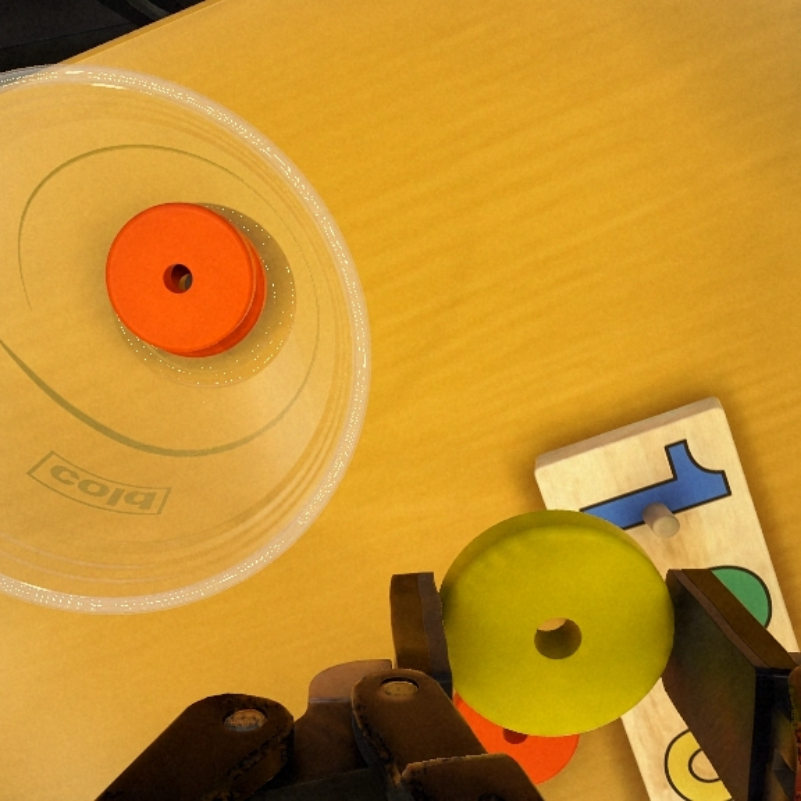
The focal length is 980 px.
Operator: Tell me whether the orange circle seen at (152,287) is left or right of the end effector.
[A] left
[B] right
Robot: A
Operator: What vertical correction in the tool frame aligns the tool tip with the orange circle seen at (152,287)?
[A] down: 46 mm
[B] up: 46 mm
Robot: B
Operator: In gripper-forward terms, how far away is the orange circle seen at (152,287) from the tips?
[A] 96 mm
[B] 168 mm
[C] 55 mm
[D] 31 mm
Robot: A
